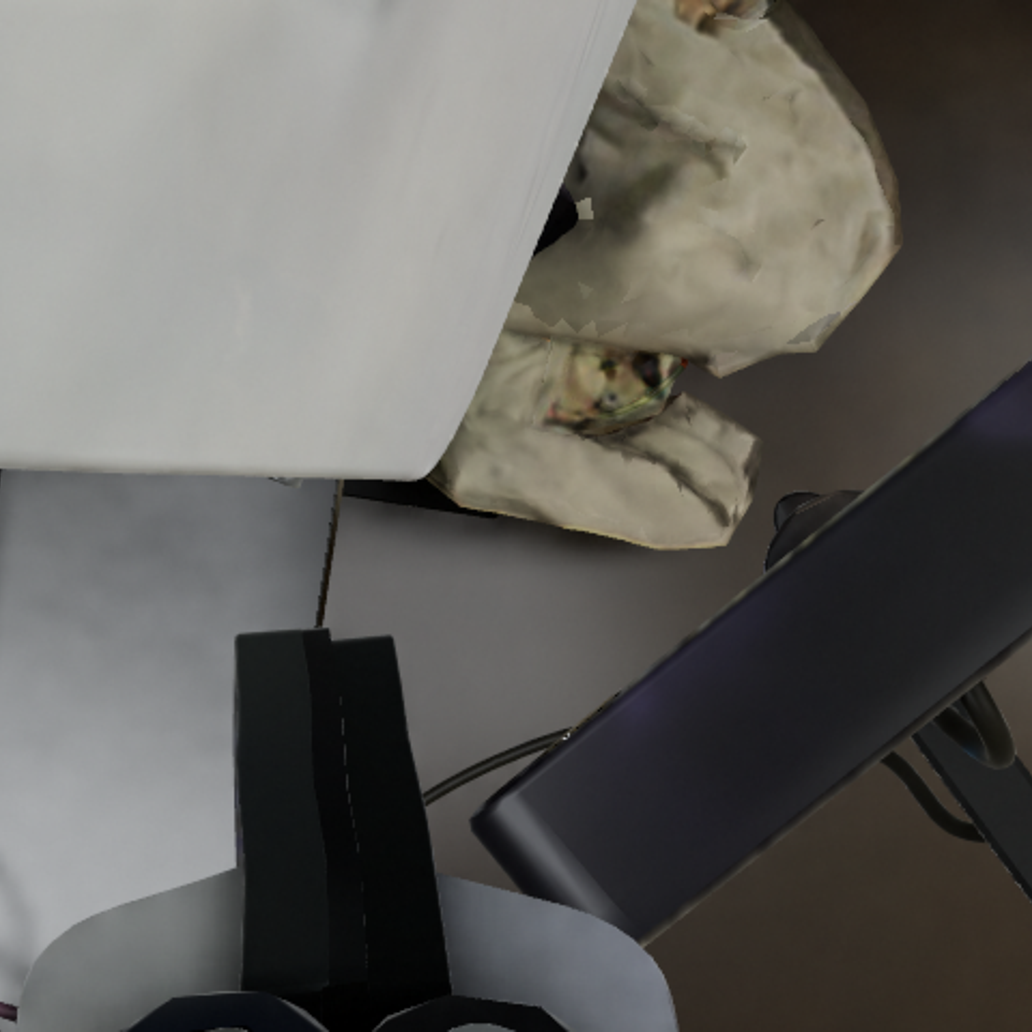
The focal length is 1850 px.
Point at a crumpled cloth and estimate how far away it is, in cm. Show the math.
Pixel: (596, 375)
Edge pixels: (542, 382), (664, 402)
Span in the image = sqrt((664 - 542)**2 + (402 - 382)**2) = 124 px
True span ~ 10.1 cm
Depth = focal length * true span / span in the image = 1850 * 10.1 / 124 = 150.7 cm
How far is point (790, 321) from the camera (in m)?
1.455
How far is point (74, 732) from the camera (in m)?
0.765
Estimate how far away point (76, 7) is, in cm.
10.5
